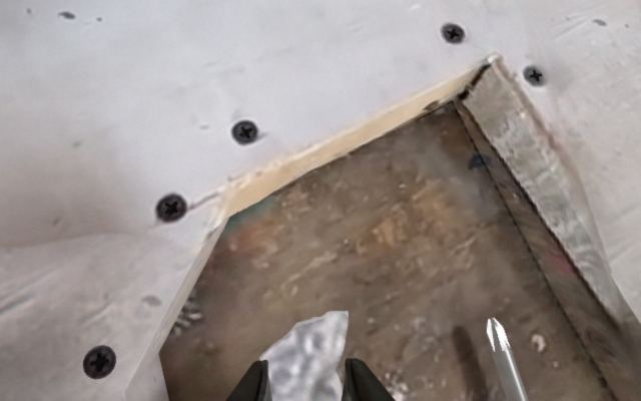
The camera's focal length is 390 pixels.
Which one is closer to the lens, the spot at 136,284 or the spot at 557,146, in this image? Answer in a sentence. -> The spot at 136,284 is the nearer one.
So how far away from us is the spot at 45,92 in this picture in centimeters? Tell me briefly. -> 12.0 cm from the camera.
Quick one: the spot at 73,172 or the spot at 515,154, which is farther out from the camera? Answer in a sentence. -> The more distant is the spot at 515,154.
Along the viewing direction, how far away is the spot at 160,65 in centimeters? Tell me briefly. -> Approximately 12.5 cm.
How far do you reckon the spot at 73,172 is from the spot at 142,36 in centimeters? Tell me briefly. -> Just about 5.0 cm.
